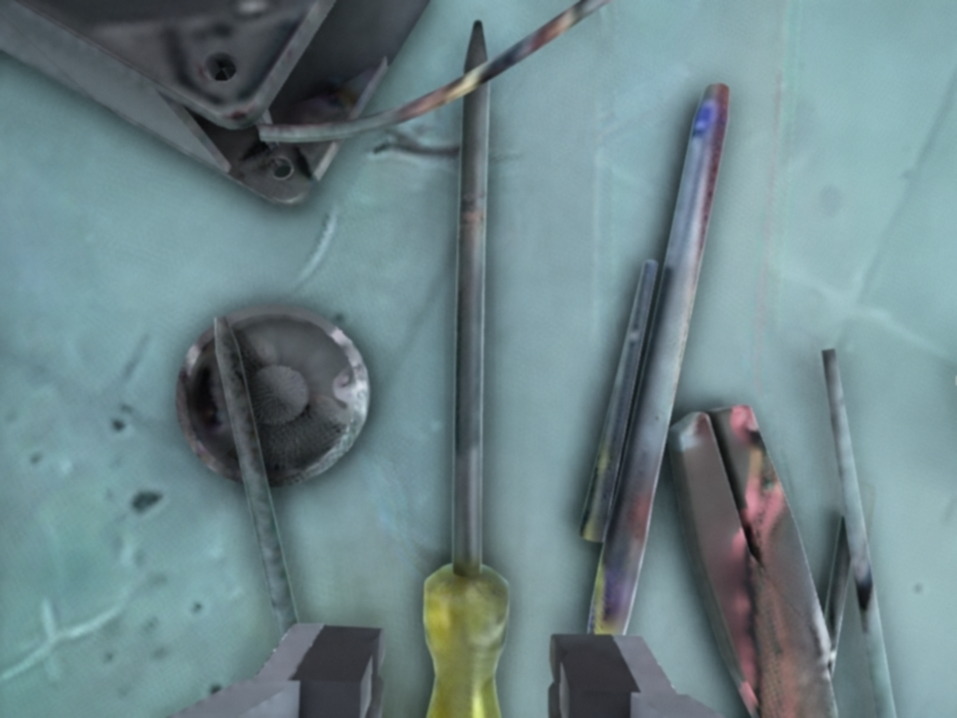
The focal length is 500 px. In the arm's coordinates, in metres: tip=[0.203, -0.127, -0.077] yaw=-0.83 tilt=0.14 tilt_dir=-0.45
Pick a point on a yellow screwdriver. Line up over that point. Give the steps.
Yellow screwdriver: pixel (479, 632)
Where the gripper would land: (461, 642)
Offset right in the picture ≈ 0.003 m
Offset up in the picture ≈ 0.002 m
Picture right, in the arm's axes = (cos(yaw), sin(yaw)) = (cos(-0.83), sin(-0.83)) = (0.675, -0.738)
Picture up, in the arm's axes = (-sin(yaw), cos(yaw)) = (0.738, 0.675)
Move = offset right × picture right + offset up × picture up = 0.003 × (0.675, -0.738) + 0.002 × (0.738, 0.675) = (0.004, -0.001) m
New position = tip + move = (0.203, -0.127) + (0.004, -0.001) = (0.207, -0.128) m
Distance to move = √(0.004² + (-0.001)²) = 0.004 m
Already lined up (within 0.02 m)? 0.004 < 0.02, so yes
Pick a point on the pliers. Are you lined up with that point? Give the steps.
Pliers: pixel (750, 542)
Where the gripper would land: (461, 642)
Offset right in the picture ≈ 0.067 m
Offset up in the picture ≈ 0.015 m
Picture right, in the arm's axes = (cos(yaw), sin(yaw)) = (cos(-0.83), sin(-0.83)) = (0.675, -0.738)
Picture up, in the arm's axes = (-sin(yaw), cos(yaw)) = (0.738, 0.675)
Move = offset right × picture right + offset up × picture up = 0.067 × (0.675, -0.738) + 0.015 × (0.738, 0.675) = (0.056, -0.039) m
New position = tip + move = (0.203, -0.127) + (0.056, -0.039) = (0.259, -0.166) m
Distance to move = √(0.056² + (-0.039)²) = 0.068 m
Lined up (within 0.02 m)? 0.068 ≥ 0.02, so no
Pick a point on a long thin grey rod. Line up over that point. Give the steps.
Long thin grey rod: pixel (850, 513)
Where the gripper would land: (461, 642)
Offset right in the picture ≈ 0.092 m
Offset up in the picture ≈ 0.022 m
Picture right, in the arm's axes = (cos(yaw), sin(yaw)) = (cos(-0.83), sin(-0.83)) = (0.675, -0.738)
Picture up, in the arm's axes = (-sin(yaw), cos(yaw)) = (0.738, 0.675)
Move = offset right × picture right + offset up × picture up = 0.092 × (0.675, -0.738) + 0.022 × (0.738, 0.675) = (0.078, -0.053) m
New position = tip + move = (0.203, -0.127) + (0.078, -0.053) = (0.281, -0.180) m
Distance to move = √(0.078² + (-0.053)²) = 0.094 m
Already lined up (within 0.02 m)? 0.094 ≥ 0.02, so no
